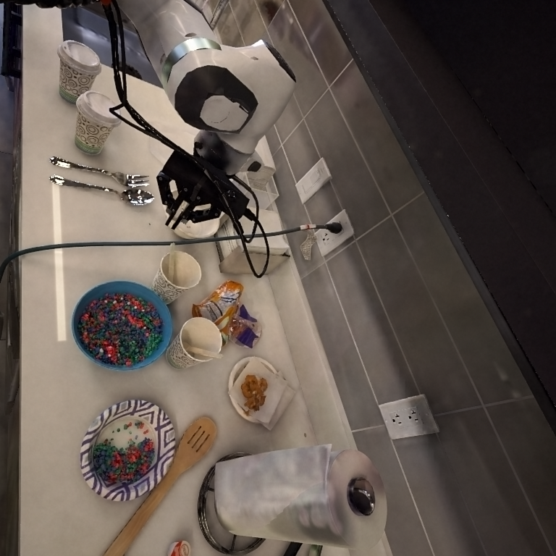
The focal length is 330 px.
1. Depth estimate for the metal spoon located at 126,195, please.
A: 82.8 cm
B: 175.1 cm
A
2. Which lies at a shorter distance from the camera: the paper towel roll located at 317,507 or the patterned paper bowl located at 160,424?
A: the patterned paper bowl
B: the paper towel roll
B
3. From where this photo was taken, how far away is the paper cup located at 84,139?
A: 77.9 cm
B: 129.4 cm
A
4. the point at 330,389 vs the point at 465,397, which is further away
A: the point at 465,397
B: the point at 330,389
B
